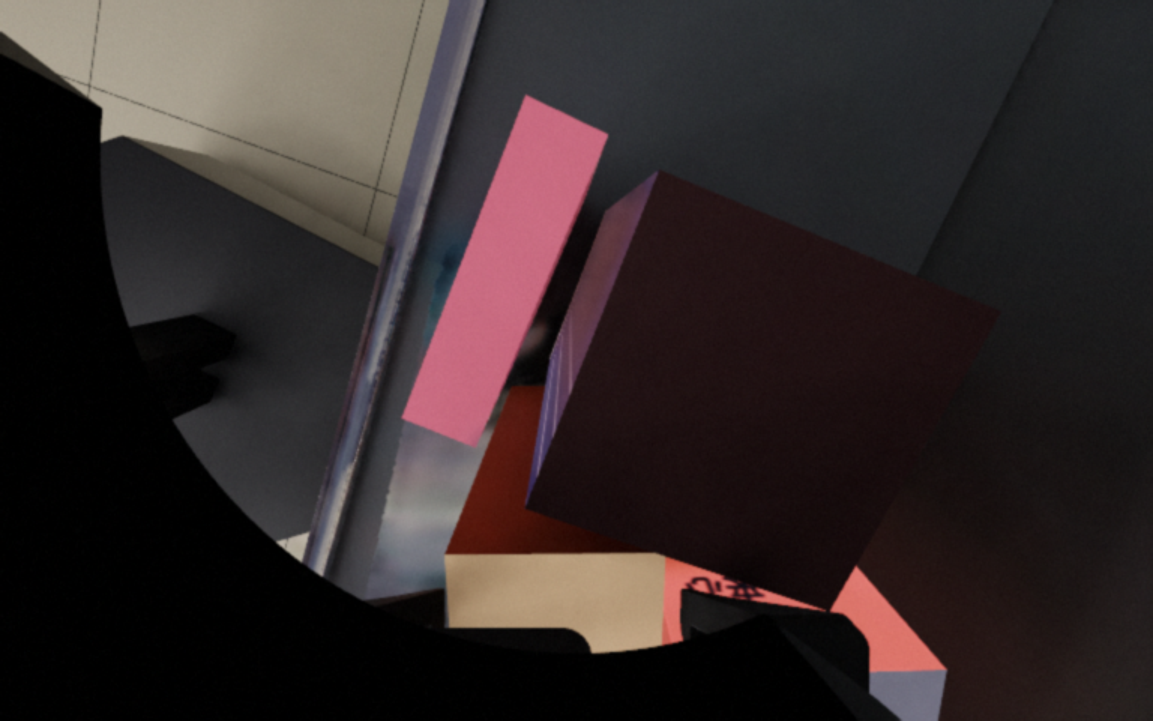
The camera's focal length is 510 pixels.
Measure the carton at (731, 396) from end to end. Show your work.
Physical size ~ 13.4 cm
Opposite edges: (561, 326), (909, 470)
Size in the image = sqrt((909 - 561)**2 + (470 - 326)**2) = 377 px
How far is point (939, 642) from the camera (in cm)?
23.8
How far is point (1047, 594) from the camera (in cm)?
20.2
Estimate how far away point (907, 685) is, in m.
0.164
